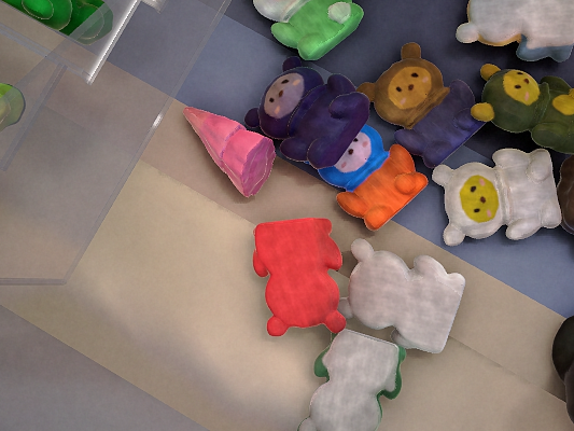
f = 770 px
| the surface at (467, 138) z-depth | 351 mm |
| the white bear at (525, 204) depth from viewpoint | 344 mm |
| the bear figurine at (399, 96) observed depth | 351 mm |
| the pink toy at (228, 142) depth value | 344 mm |
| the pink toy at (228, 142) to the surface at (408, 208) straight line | 91 mm |
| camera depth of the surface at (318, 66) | 372 mm |
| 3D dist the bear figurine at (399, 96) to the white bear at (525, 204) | 75 mm |
